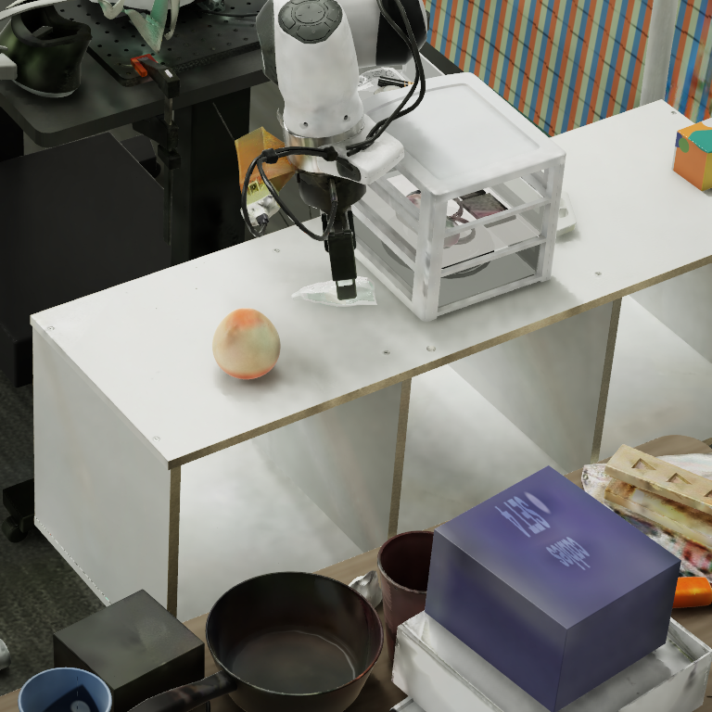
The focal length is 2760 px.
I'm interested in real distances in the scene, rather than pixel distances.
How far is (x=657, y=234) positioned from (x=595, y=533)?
77.5 centimetres

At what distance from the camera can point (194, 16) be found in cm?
368.6

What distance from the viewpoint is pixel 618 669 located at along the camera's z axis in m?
2.584

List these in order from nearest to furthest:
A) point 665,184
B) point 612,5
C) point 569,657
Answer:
point 569,657 → point 665,184 → point 612,5

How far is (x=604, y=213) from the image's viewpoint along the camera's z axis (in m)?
3.303

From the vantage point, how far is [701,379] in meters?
3.552

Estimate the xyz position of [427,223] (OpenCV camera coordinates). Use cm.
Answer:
(7.9, -14.5, 303.6)

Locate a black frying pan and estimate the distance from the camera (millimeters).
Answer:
[251,640], 2791 millimeters

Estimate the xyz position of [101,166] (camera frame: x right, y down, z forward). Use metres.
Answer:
(-0.411, -0.306, 4.459)

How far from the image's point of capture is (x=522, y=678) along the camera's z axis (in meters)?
2.555

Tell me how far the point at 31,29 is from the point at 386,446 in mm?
829

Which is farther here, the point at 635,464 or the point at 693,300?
the point at 693,300

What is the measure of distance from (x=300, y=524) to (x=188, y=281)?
338 mm

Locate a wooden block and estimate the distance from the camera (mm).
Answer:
(649, 495), 2988 mm

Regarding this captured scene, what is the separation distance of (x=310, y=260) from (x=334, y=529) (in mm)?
329

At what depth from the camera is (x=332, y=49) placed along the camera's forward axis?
2.889 metres

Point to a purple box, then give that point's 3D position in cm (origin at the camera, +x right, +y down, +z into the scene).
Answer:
(582,573), at (20.8, 19.9, 253.3)

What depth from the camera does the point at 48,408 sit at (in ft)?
10.255

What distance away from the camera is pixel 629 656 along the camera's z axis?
258.5 cm

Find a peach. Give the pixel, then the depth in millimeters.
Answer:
(238, 344), 2965 millimeters

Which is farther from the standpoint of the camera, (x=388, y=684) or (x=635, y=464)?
(x=635, y=464)
